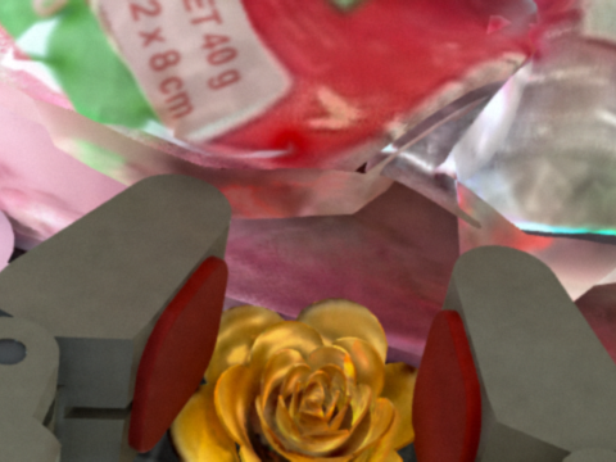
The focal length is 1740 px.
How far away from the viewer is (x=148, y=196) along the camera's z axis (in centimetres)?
30.6

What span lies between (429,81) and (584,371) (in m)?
0.056

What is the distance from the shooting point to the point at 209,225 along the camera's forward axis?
302 millimetres

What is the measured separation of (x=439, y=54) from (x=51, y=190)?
0.106 meters

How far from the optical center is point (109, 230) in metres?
0.297

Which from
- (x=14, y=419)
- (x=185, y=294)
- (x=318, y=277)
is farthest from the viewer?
(x=318, y=277)

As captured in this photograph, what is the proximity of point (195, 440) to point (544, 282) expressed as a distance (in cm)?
6.8

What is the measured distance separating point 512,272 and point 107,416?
7.5cm

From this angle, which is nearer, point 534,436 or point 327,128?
point 534,436

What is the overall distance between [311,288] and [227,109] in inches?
3.13

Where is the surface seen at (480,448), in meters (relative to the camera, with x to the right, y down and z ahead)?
(0.028, 0.035, 0.283)

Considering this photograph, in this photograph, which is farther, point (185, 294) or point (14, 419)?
point (185, 294)

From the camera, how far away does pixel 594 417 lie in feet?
0.920

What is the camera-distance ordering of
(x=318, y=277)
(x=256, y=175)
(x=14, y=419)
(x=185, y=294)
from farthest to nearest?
1. (x=318, y=277)
2. (x=256, y=175)
3. (x=185, y=294)
4. (x=14, y=419)

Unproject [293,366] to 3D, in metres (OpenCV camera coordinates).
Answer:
(-0.003, 0.024, 0.311)

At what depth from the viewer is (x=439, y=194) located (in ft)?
1.036

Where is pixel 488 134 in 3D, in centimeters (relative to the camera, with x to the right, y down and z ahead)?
(3.2, -1.7, 31.0)

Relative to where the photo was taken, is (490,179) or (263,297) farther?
(263,297)

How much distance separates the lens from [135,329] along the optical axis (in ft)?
0.915

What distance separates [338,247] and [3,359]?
0.355 feet

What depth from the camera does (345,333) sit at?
326 millimetres

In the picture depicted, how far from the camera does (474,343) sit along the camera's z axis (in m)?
0.290

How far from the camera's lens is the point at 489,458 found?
0.281m
